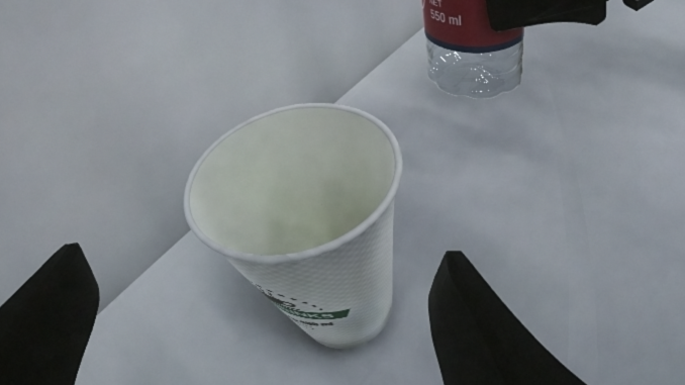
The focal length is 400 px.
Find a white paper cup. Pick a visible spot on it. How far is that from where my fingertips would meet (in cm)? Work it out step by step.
Where the fingertips would meet: at (255, 275), depth ≈ 10.5 cm
White paper cup: at (307, 172), depth ≈ 20.3 cm
Forward = object depth − fingertip depth = 20.3 − 10.5 = 9.8 cm
Right of the fingertips ≈ 1.7 cm
Down from the fingertips ≈ -2.7 cm
Distance = √(forward² + right² + down²) = √(9.8² + 1.7² + (-2.7)²) = 10.3 cm
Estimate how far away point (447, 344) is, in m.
0.091
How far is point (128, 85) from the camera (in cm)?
25.1
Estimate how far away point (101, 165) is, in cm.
25.7
